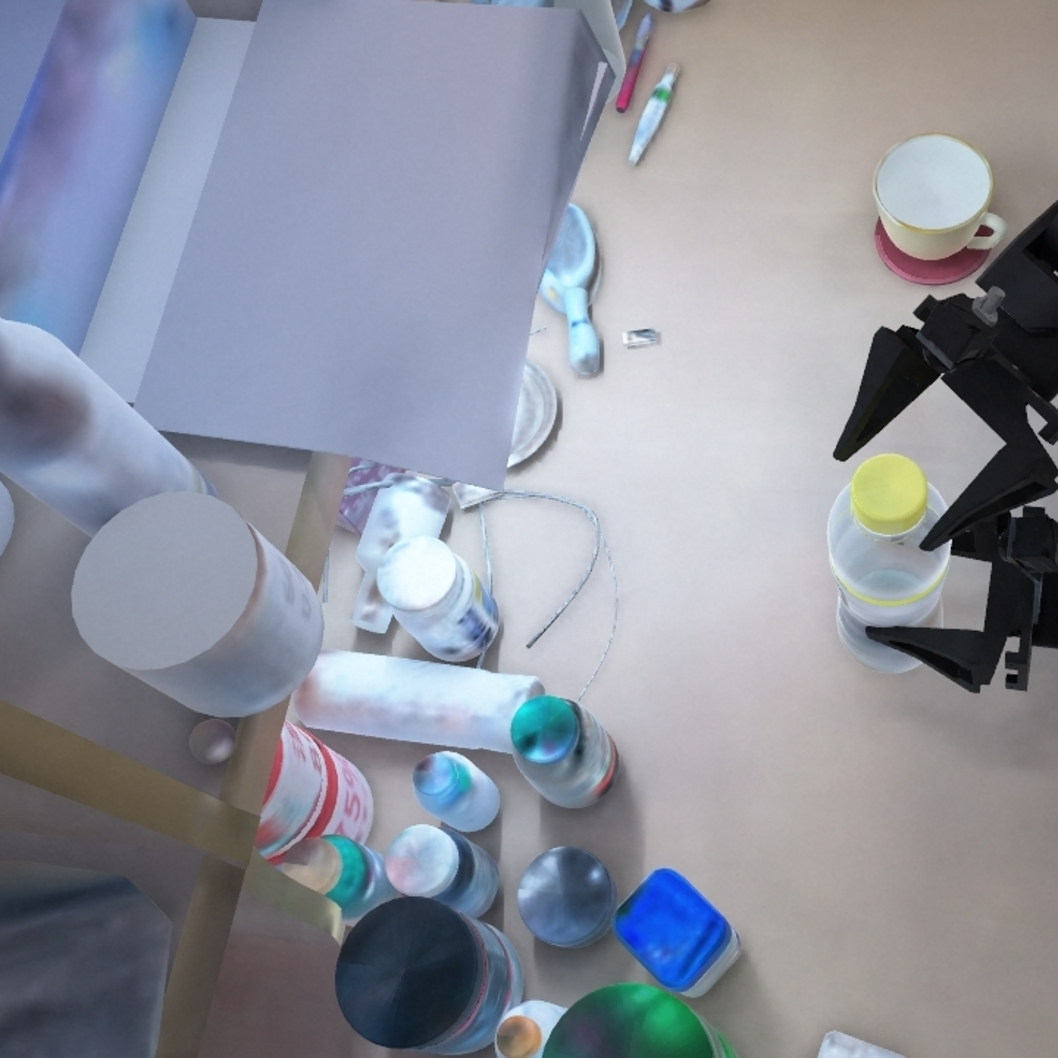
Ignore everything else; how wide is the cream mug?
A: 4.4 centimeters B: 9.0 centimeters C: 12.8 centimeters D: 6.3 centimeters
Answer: B
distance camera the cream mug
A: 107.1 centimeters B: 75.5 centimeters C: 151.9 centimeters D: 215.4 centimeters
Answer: A
